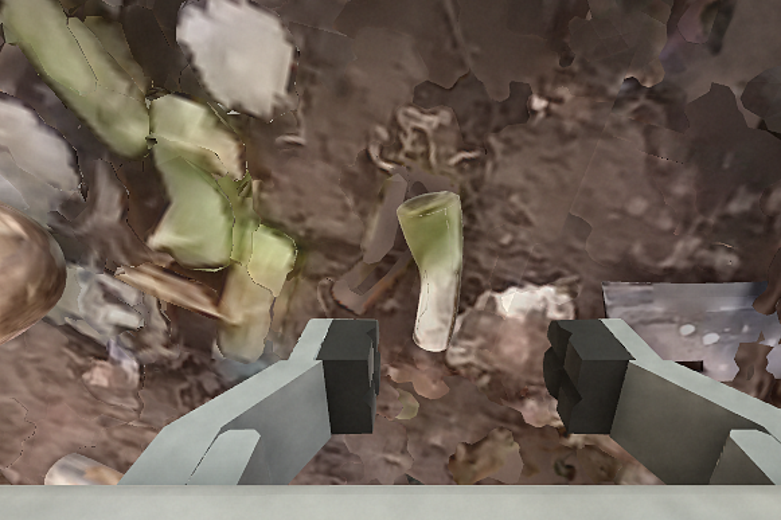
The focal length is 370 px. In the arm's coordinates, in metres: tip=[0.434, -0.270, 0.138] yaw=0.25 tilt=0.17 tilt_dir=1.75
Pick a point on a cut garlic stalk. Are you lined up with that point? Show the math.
Cut garlic stalk: pixel (433, 229)
Going straight down, the gripper lands at: (448, 294)
Gap right in the picture ≈ -0.005 m
Gap up in the picture ≈ 0.023 m
Picture right, in the arm's axes = (cos(yaw), sin(yaw)) = (cos(0.25), sin(0.25)) = (0.969, 0.247)
Picture up, in the arm's axes = (-sin(yaw), cos(yaw)) = (-0.247, 0.969)
Move = gap right * picture right + gap up * picture up = -0.005 * (0.969, 0.247) + 0.023 * (-0.247, 0.969) = (-0.011, 0.021) m
Goal = tip + move = (0.434, -0.270) + (-0.011, 0.021) = (0.423, -0.249) m
Length of the move = sqrt((-0.011)^2 + 0.021^2) = 0.024 m
Lined up (within 0.02 m)? 0.024 >= 0.02, so no
